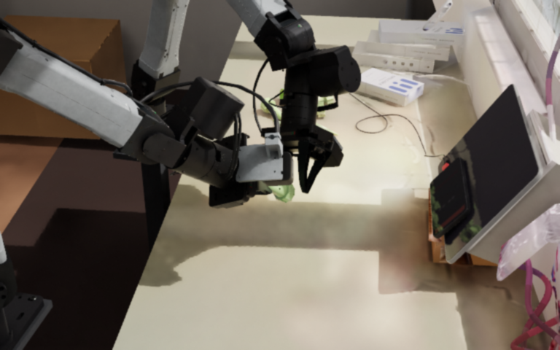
true distance the black phone located at (455, 203) to the white box located at (386, 82) = 0.59 m
true distance the black tablet located at (503, 162) to the spot at pixel (27, 196) = 1.97 m
true distance the translucent bag located at (512, 257) to the spot at pixel (47, 179) = 2.10 m
true distance the spot at pixel (260, 146) to the spot at pixel (464, 304) = 0.39 m
true distance the spot at pixel (17, 179) to the spot at pixel (375, 209) = 1.83 m
estimated depth of the spot at pixel (375, 209) = 1.29 m
